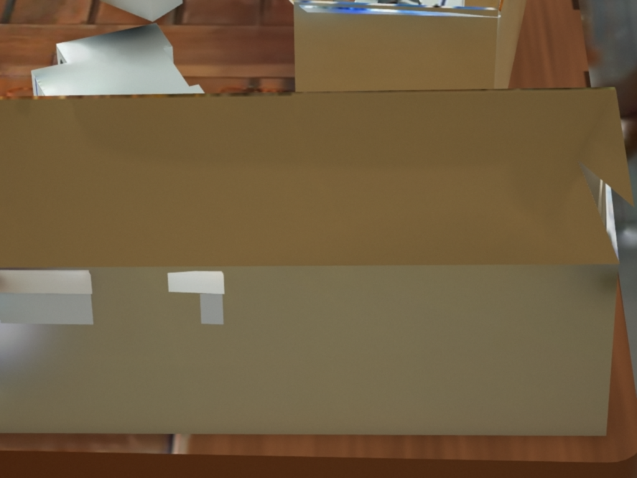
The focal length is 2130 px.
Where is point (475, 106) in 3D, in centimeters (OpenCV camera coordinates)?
(6.1, -5.1, 82.6)

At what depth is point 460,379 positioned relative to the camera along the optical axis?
892 millimetres

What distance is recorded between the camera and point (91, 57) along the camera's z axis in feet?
3.572

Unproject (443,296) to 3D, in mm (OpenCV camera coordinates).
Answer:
(51, 23, 866)

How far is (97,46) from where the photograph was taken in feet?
3.599

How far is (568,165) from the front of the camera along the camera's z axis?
0.840m

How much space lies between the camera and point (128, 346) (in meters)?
0.884

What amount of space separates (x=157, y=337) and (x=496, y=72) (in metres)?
0.249

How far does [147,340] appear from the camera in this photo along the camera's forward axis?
2.893ft

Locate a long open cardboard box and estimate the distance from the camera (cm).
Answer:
[467,218], 84.8 cm

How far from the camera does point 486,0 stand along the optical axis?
1204 mm

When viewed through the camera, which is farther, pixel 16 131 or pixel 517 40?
pixel 517 40

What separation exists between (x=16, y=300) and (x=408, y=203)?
165 millimetres

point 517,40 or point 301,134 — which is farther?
point 517,40

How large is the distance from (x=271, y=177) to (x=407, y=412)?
0.420 ft

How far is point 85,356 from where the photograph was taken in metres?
0.887

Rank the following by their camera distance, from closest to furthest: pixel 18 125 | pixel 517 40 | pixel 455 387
pixel 18 125
pixel 455 387
pixel 517 40

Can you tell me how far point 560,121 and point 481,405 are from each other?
0.453ft
